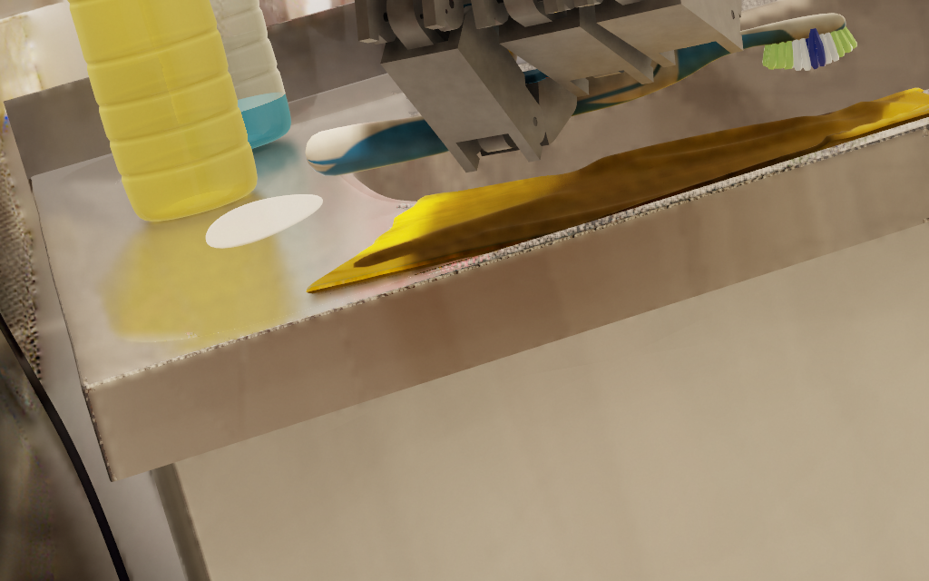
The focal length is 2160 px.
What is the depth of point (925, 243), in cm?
72.4
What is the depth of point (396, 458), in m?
0.694
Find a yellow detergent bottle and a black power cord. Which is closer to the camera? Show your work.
Yellow detergent bottle: pixel (203, 130), depth ≈ 92.2 cm
Black power cord: pixel (44, 401), depth ≈ 115.7 cm
Depths: 92.2 < 115.7
Answer: yellow detergent bottle
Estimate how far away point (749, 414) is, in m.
0.719
